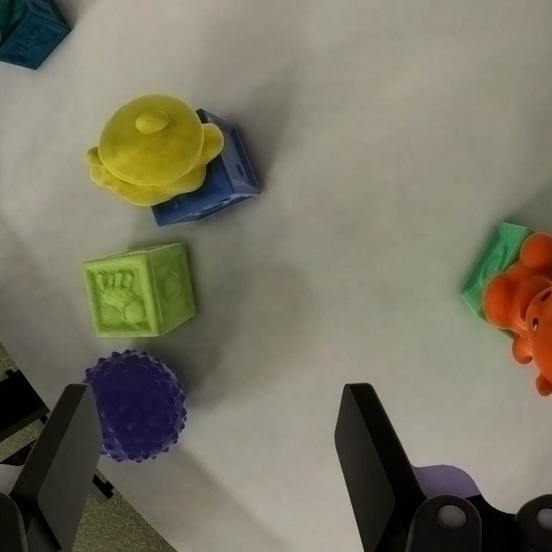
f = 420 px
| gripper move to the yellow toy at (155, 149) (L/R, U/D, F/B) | 3 centimeters left, then 6 centimeters up, then 8 centimeters forward |
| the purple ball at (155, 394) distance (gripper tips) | 18 centimeters |
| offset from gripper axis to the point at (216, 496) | 1 centimeter left, then 24 centimeters down |
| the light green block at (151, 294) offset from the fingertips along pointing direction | 15 centimeters |
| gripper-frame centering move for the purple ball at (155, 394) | 5 centimeters left, then 10 centimeters down |
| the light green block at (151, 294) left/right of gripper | Left |
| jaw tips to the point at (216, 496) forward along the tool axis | 16 centimeters |
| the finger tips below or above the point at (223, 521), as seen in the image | Above |
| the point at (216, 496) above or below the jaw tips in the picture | Below |
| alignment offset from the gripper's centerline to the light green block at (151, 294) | 4 centimeters left, then 4 centimeters down |
